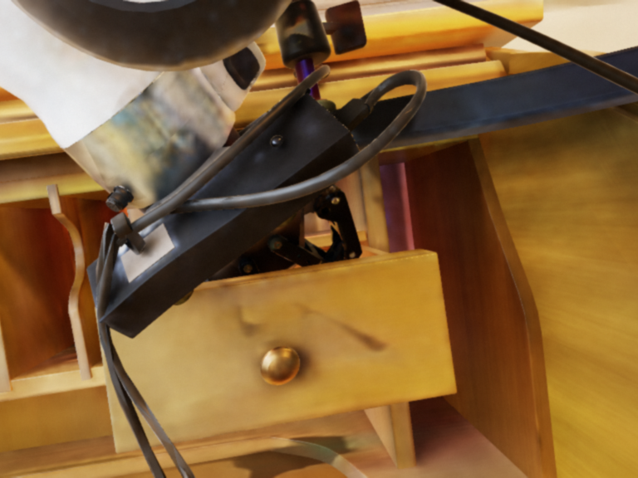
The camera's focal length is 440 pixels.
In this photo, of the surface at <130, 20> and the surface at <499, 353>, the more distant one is the surface at <499, 353>.
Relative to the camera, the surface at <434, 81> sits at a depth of 363 millimeters.
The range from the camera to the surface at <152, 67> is 134 millimeters.
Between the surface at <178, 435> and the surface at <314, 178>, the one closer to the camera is the surface at <314, 178>.
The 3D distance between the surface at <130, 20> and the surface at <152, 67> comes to 28 millimeters.
